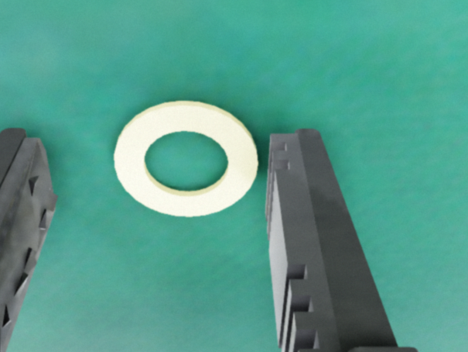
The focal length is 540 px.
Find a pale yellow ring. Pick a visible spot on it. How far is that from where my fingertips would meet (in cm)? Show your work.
Where the fingertips would meet: at (163, 172), depth: about 8.4 cm
Pale yellow ring: at (231, 188), depth: about 9.2 cm
Ahead = object depth - fingertip depth = 9.2 - 8.4 = 0.8 cm
Right of the fingertips: about 1.1 cm
Down from the fingertips: about 0.4 cm
Distance = sqrt(ahead^2 + right^2 + down^2) = sqrt(0.8^2 + 1.1^2 + 0.4^2) = 1.4 cm
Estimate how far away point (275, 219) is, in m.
0.07
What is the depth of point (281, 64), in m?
0.08
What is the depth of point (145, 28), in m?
0.08
